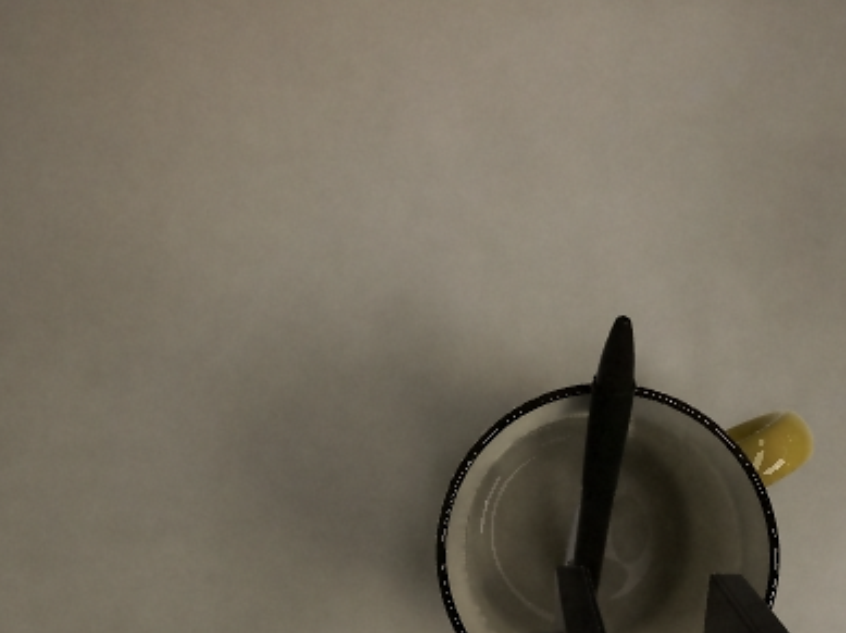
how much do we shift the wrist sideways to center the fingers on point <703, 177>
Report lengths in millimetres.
49 to the right

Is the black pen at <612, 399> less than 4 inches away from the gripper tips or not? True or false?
true

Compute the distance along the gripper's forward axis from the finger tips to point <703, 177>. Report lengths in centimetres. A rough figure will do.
17

